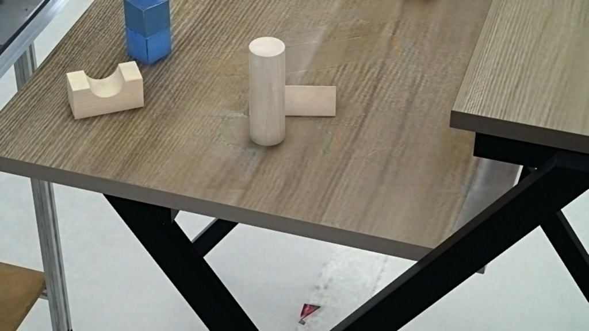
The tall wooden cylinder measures 3cm across.
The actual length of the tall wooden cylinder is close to 9cm.
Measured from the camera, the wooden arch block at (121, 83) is 115cm away.
